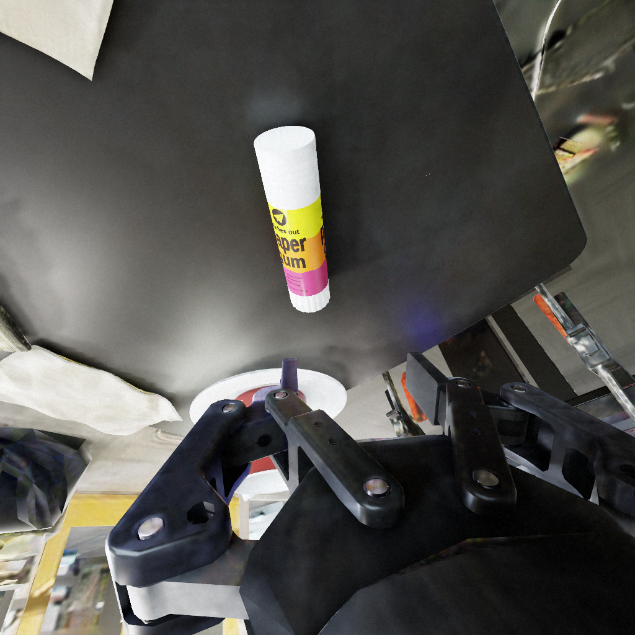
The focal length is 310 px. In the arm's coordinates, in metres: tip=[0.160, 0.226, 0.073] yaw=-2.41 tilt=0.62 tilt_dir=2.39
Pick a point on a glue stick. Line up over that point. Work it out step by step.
Glue stick: at (306, 245)
Spot straight below the gripper: (327, 277)
Error right in the picture: about -0.016 m
Error up in the picture: about 0.035 m
Picture right, in the arm's axes = (cos(yaw), sin(yaw)) = (cos(-2.41), sin(-2.41)) = (-0.744, -0.668)
Picture up, in the arm's axes = (-sin(yaw), cos(yaw)) = (0.668, -0.744)
Move = error right * picture right + error up * picture up = -0.016 * (-0.744, -0.668) + 0.035 * (0.668, -0.744) = (0.035, -0.015) m
Target = tip + move = (0.160, 0.226) + (0.035, -0.015) = (0.195, 0.211) m
Distance to move = sqrt(0.035^2 + (-0.015)^2) = 0.038 m
Already lined up (within 0.02 m)? 0.038 >= 0.02, so no
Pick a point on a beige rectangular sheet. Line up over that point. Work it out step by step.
Beige rectangular sheet: at (97, 389)
Spot straight below the gripper: (327, 277)
Error right in the picture: about -0.220 m
Error up in the picture: about -0.141 m
Picture right, in the arm's axes = (cos(yaw), sin(yaw)) = (cos(-2.41), sin(-2.41)) = (-0.744, -0.668)
Picture up, in the arm's axes = (-sin(yaw), cos(yaw)) = (0.668, -0.744)
Move = error right * picture right + error up * picture up = -0.220 * (-0.744, -0.668) + (-0.141) * (0.668, -0.744) = (0.069, 0.252) m
Target = tip + move = (0.160, 0.226) + (0.069, 0.252) = (0.229, 0.478) m
Distance to move = sqrt(0.069^2 + 0.252^2) = 0.261 m
Already lined up (within 0.02 m)? 0.261 >= 0.02, so no
